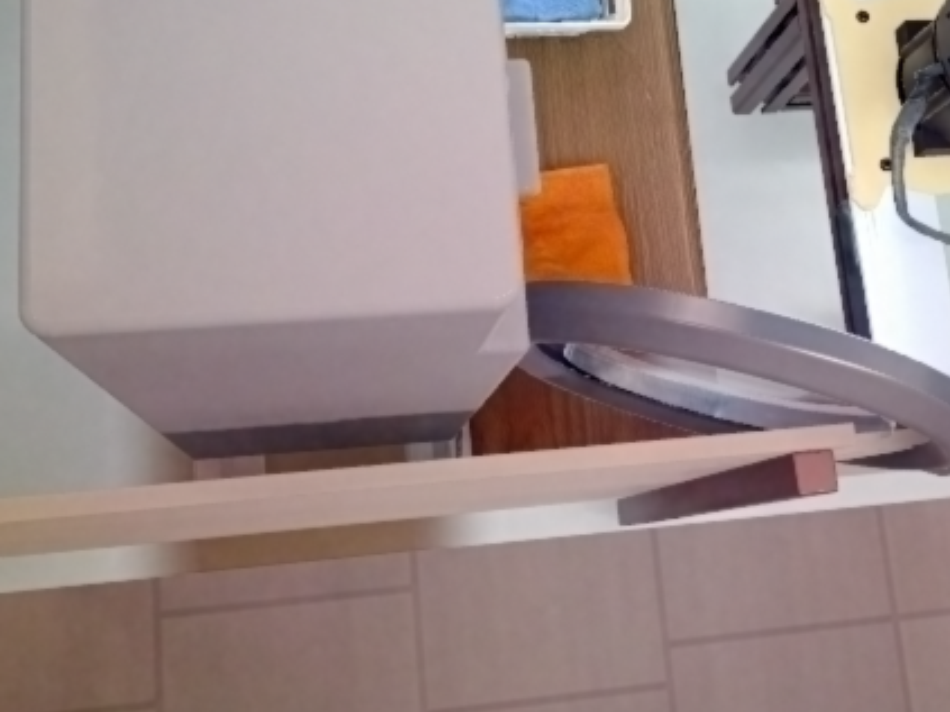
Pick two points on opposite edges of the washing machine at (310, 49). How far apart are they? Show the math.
True size ≈ 14.2 cm
Opposite edges: (20, 49), (502, 49)
Apparent size = 502 - 20 = 482 px
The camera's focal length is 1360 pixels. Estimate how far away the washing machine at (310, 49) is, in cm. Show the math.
Distance = focal length * true size / apparent size = 1360 * 14.2 / 482 = 40.1 cm
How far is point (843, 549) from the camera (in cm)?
177.1
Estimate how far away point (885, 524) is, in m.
1.79
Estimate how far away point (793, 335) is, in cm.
56.7
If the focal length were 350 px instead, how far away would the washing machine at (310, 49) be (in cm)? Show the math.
Distance = focal length * true size / apparent size = 350 * 14.2 / 482 = 10.3 cm
